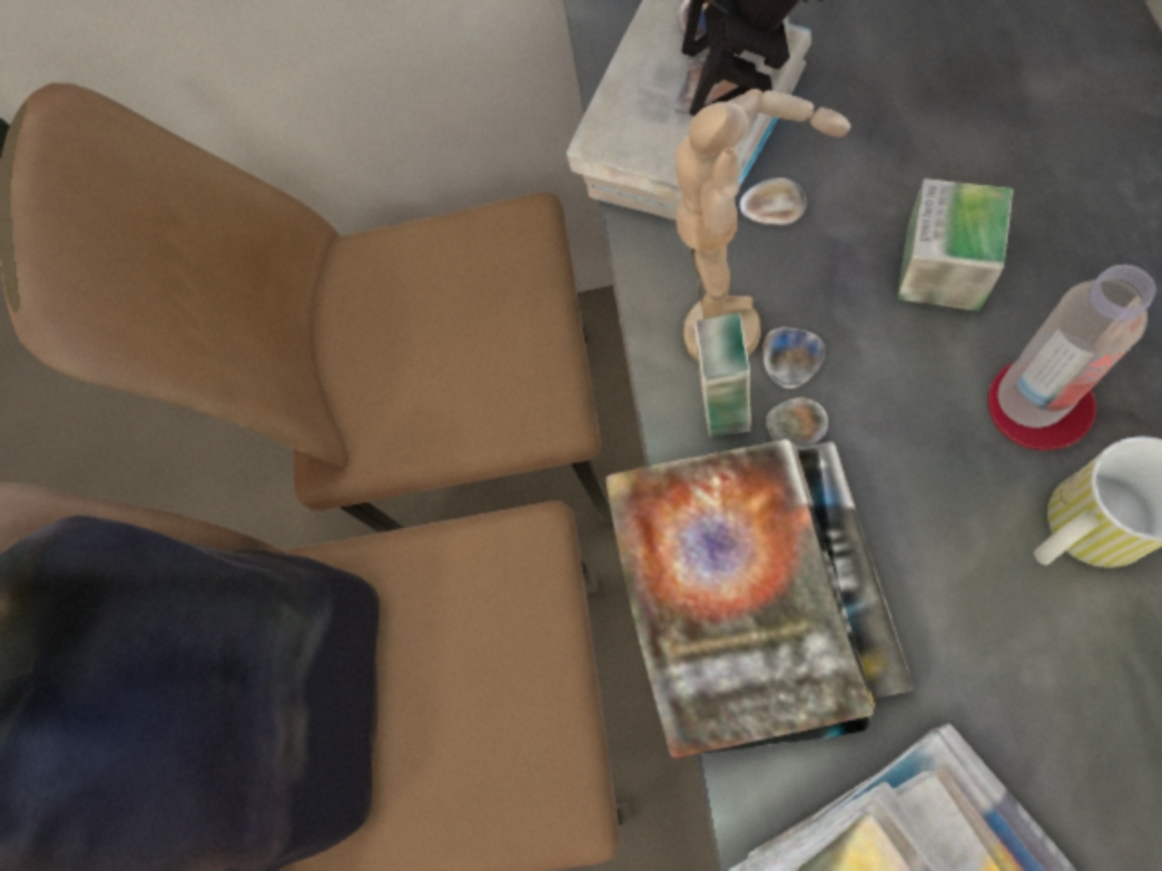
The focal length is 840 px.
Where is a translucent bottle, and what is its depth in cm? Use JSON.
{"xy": [1035, 380], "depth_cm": 66.5}
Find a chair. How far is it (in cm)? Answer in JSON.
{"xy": [345, 362], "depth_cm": 123.2}
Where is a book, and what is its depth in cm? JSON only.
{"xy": [955, 830], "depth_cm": 57.6}
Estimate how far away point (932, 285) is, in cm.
76.3
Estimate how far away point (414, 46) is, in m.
1.111
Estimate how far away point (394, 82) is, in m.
1.163
